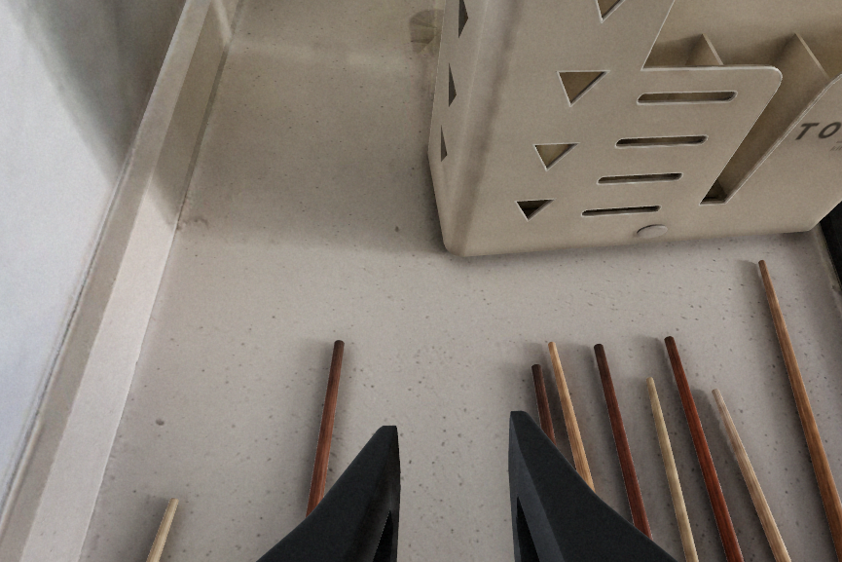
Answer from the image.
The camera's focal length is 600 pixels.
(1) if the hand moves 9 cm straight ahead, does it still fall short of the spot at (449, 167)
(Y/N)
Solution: Y
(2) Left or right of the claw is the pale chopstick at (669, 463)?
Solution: right
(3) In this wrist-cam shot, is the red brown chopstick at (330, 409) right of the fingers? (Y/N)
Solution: N
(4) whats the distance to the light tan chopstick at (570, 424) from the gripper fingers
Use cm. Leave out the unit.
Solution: 17.4
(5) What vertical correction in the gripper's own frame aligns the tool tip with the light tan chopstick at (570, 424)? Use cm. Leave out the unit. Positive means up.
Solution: -10.7
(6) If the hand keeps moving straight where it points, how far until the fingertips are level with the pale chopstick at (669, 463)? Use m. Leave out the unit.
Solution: 0.116
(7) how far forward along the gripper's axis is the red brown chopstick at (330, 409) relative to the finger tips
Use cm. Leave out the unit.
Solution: 12.1
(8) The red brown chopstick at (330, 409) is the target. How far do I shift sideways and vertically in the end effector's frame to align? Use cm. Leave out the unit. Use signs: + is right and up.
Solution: (-5.4, -9.4)
